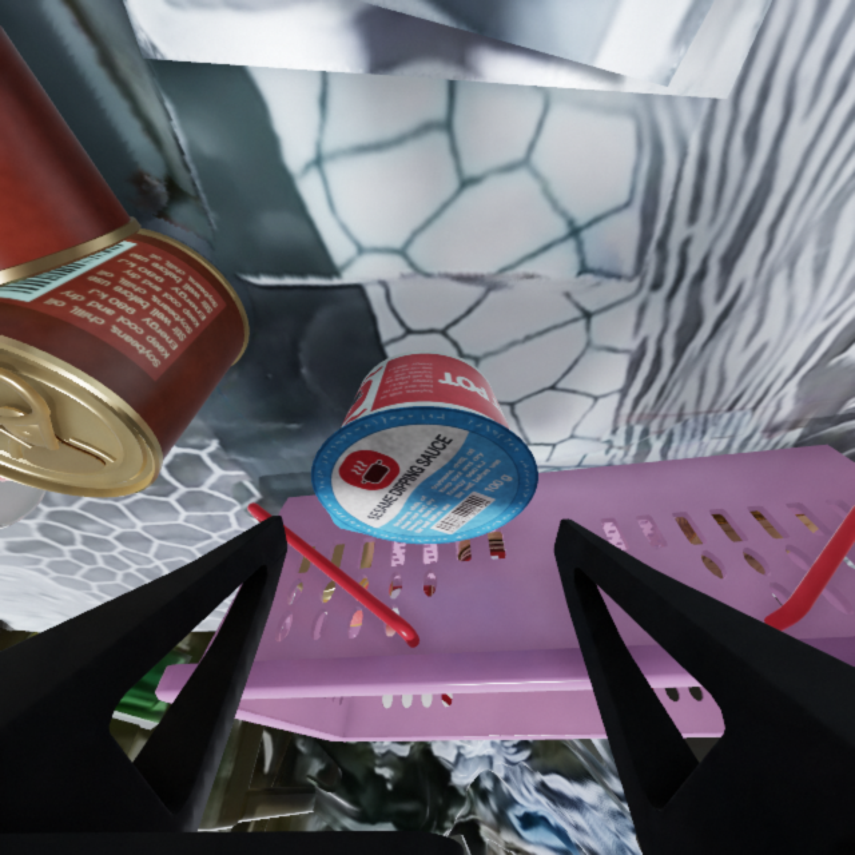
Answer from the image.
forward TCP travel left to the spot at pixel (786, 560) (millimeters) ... 12
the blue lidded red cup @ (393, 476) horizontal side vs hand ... left
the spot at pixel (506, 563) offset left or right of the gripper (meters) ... 0.038 right
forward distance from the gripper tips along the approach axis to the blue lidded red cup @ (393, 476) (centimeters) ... 1.5
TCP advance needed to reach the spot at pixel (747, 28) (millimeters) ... 21
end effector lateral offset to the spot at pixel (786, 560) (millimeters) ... 145 right
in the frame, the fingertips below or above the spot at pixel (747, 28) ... below
